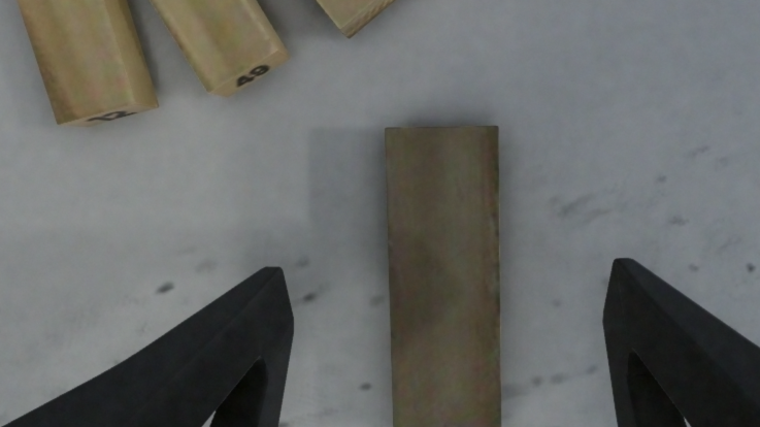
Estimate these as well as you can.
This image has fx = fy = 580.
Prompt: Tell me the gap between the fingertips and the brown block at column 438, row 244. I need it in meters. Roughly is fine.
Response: 0.02 meters

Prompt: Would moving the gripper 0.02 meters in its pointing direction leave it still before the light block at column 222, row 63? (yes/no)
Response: yes

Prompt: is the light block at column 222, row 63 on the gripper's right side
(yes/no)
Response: no

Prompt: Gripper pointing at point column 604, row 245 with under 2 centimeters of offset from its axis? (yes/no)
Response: no

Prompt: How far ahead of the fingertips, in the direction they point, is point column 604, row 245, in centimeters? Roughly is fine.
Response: 3 centimeters

